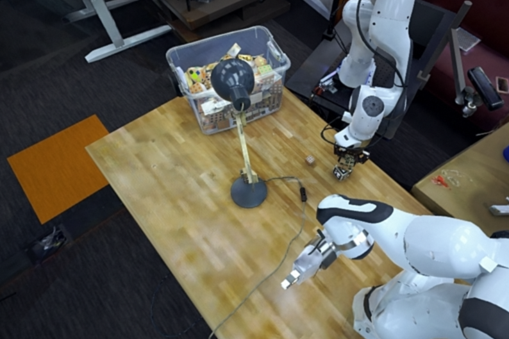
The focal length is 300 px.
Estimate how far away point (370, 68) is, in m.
1.397
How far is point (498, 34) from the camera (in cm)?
223.8
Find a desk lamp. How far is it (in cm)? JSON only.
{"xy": [227, 82], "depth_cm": 95.3}
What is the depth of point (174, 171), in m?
1.245
